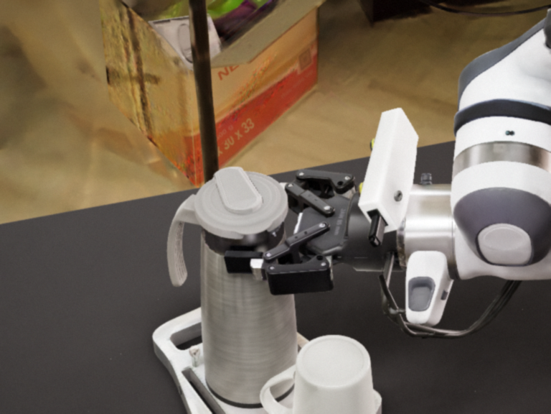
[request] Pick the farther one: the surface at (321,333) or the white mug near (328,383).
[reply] Farther: the surface at (321,333)
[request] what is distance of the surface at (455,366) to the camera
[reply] 1.70 metres or so.
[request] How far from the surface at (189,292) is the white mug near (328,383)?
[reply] About 0.35 metres.
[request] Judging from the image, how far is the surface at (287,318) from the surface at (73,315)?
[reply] Close to 0.30 metres.
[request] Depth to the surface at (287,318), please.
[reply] I'd say 1.59 metres.
